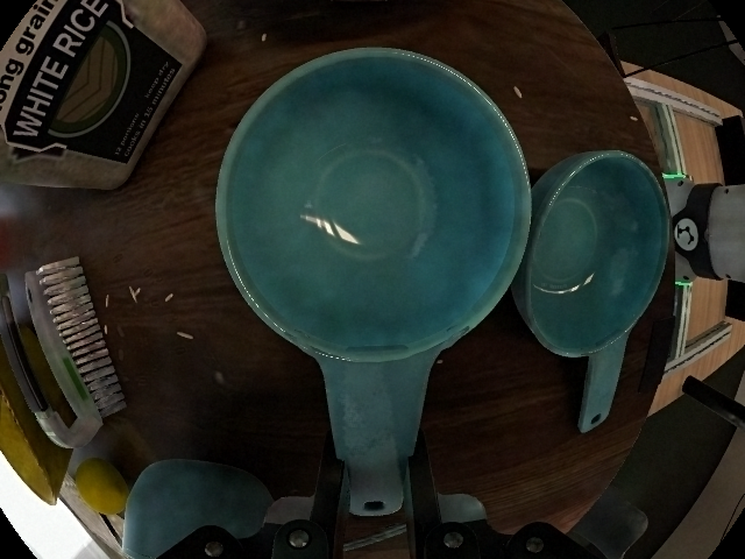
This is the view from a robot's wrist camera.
how far the scrub brush from gripper fingers
In millimetres, please. Format: JSON
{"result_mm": 168}
